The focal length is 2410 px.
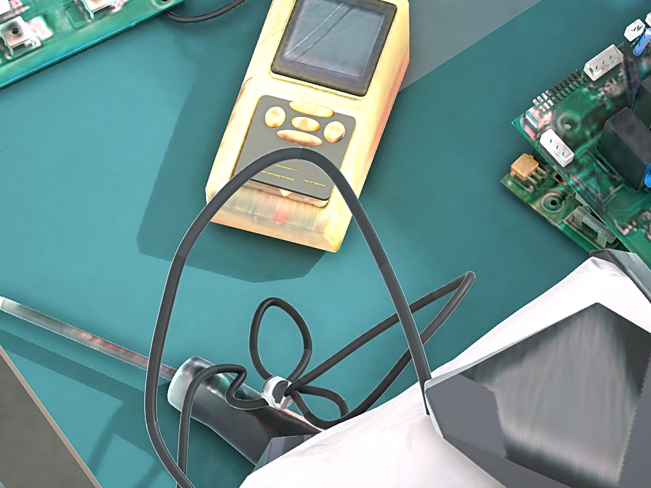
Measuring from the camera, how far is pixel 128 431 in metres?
1.091

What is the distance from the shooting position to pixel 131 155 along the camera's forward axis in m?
1.164

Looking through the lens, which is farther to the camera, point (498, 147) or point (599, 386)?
point (498, 147)

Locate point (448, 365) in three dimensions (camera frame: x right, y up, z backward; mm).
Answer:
(48, -47, -932)

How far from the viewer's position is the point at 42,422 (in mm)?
1909

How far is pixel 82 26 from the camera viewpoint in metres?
1.194

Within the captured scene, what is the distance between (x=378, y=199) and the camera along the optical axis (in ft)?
3.778

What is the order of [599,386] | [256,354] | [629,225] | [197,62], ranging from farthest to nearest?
[197,62] → [629,225] → [256,354] → [599,386]

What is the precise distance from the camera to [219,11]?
1.190 m

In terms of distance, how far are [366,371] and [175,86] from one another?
18.2 cm

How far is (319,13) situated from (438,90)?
71 mm

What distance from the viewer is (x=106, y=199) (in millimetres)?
1151

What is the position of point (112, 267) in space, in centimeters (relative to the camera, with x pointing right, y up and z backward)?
(-10.0, -1.1, -113.3)

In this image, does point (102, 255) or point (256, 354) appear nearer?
point (256, 354)

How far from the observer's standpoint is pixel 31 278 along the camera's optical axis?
113.0cm

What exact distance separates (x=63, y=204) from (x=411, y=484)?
32.0cm

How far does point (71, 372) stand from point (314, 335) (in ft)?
0.371
